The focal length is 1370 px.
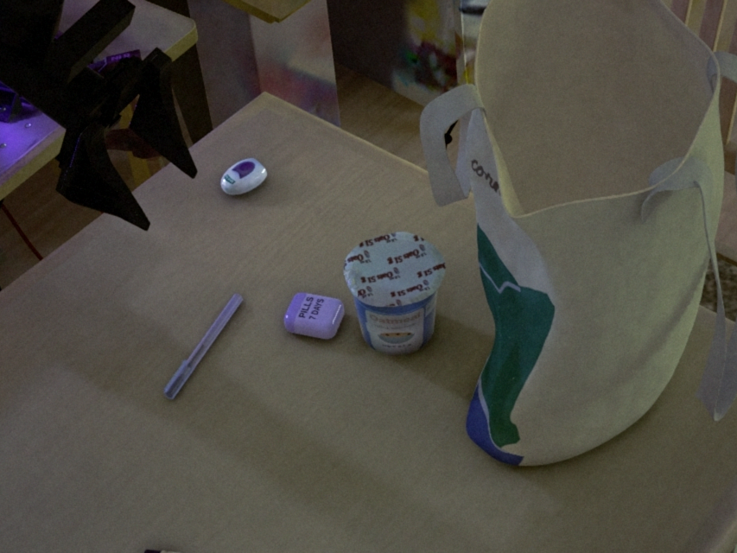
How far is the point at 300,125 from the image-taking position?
1.60m

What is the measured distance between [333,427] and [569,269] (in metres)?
0.35

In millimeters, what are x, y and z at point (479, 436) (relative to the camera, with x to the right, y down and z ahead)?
(102, 147, 1254)

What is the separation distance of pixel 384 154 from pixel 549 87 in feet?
1.03

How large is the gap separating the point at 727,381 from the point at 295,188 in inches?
22.25

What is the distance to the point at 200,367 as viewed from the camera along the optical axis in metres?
1.35

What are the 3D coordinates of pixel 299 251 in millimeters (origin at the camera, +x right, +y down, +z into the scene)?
(-73, -27, 1452)

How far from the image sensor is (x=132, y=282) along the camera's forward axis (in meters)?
1.44

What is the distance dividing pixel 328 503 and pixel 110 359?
0.29 m

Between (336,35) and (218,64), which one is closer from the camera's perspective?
(218,64)

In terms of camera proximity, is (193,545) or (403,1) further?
(403,1)

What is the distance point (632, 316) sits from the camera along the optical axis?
3.585 ft

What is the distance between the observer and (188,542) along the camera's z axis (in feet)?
3.96

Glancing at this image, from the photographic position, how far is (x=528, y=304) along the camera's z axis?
1141mm

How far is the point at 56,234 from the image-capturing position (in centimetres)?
262.5

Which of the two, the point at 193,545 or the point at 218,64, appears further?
the point at 218,64

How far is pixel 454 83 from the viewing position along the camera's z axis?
2758 mm
